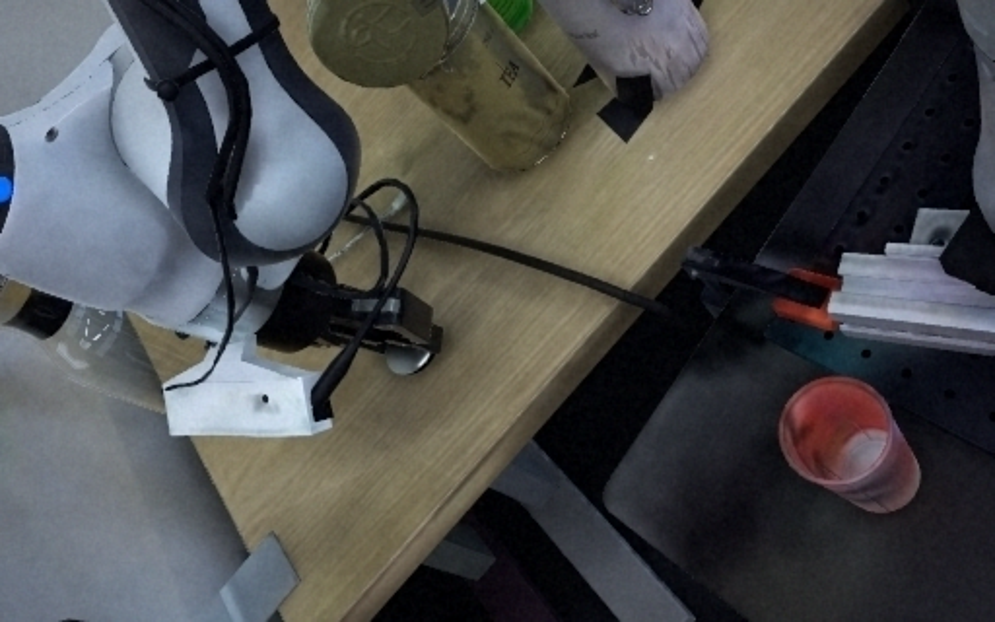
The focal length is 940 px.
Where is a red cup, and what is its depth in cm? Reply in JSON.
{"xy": [846, 432], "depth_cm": 51.7}
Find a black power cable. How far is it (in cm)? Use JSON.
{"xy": [589, 280], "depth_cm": 67.0}
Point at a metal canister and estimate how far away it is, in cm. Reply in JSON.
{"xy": [422, 41], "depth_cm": 61.6}
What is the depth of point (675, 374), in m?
1.49
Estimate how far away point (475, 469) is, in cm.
68.9
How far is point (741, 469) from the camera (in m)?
0.57
